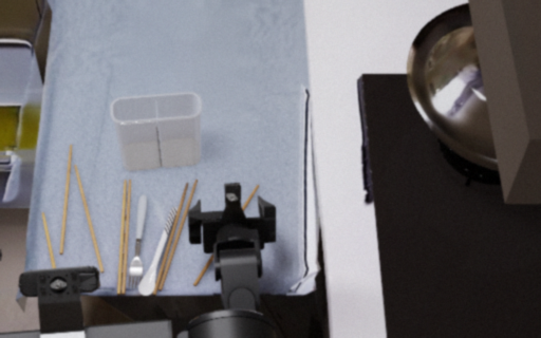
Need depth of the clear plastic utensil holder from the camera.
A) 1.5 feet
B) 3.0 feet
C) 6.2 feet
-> C
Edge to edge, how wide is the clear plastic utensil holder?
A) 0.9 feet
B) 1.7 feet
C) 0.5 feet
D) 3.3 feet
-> C
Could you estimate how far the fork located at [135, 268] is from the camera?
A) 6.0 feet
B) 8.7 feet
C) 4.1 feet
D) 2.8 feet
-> A
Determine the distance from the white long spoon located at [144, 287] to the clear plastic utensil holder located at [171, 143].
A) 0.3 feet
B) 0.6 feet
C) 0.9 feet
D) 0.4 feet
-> C
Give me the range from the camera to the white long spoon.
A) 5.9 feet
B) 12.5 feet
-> A
